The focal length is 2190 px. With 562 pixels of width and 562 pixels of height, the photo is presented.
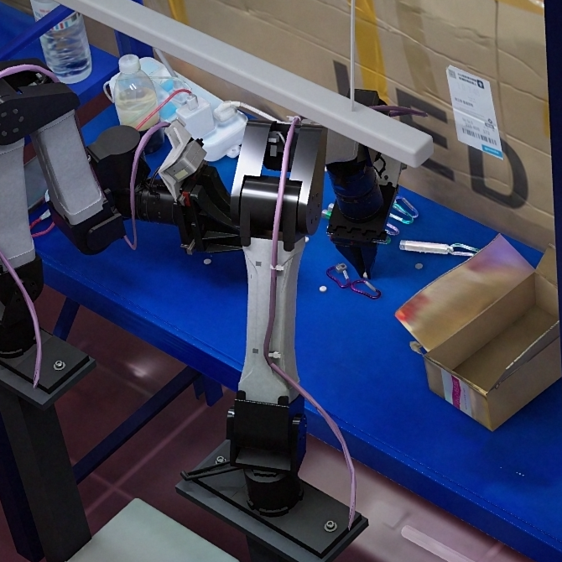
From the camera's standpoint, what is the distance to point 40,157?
2.715 m

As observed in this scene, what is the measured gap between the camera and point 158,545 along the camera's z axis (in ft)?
10.227

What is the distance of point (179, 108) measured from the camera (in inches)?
120.86

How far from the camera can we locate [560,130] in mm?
2014

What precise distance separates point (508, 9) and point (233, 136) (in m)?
0.577

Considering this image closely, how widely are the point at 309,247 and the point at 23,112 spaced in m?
0.511

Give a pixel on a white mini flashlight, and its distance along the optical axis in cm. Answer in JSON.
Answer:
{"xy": [439, 248], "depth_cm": 290.3}

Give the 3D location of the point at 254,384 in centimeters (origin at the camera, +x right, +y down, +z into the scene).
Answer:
(-3.0, 11.9, 252.1)

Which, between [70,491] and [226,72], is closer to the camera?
[226,72]

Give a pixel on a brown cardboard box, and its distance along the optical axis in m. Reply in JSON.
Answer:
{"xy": [508, 342], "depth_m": 2.769}

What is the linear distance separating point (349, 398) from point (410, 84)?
0.440m

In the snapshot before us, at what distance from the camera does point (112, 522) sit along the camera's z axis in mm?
3160

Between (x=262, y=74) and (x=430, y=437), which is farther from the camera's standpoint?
(x=430, y=437)

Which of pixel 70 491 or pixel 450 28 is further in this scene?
pixel 70 491

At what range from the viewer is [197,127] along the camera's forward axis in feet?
10.098

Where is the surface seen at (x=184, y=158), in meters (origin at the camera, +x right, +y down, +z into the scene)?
(-0.119, -0.152, 2.719)

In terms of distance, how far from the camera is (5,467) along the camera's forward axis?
3413 millimetres

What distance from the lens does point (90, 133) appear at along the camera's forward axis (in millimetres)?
3186

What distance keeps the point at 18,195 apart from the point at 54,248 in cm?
31.6
